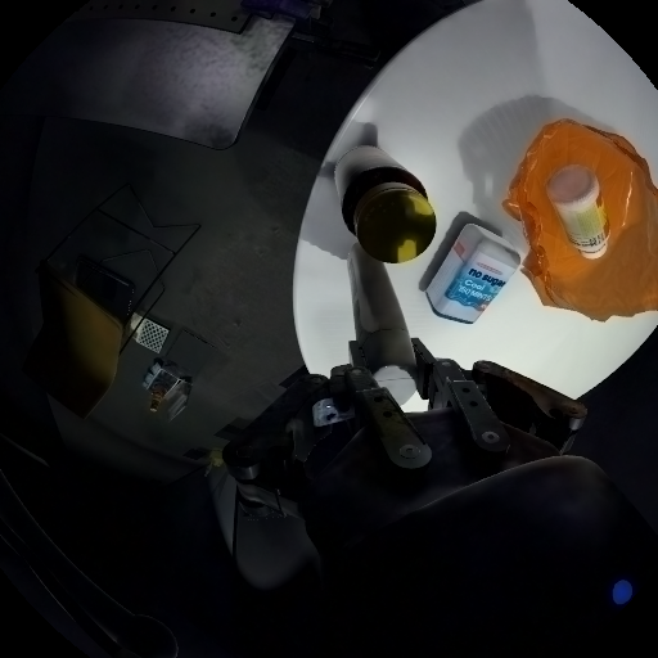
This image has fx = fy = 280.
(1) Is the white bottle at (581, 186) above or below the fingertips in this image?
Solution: Above
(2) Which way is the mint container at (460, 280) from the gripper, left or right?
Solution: right
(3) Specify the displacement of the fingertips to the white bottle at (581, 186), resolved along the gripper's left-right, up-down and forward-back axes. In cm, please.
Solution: 18.7 right / 13.8 up / 2.4 forward
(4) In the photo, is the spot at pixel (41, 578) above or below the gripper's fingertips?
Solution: Below
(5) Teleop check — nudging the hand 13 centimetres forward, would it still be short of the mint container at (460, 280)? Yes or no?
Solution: No
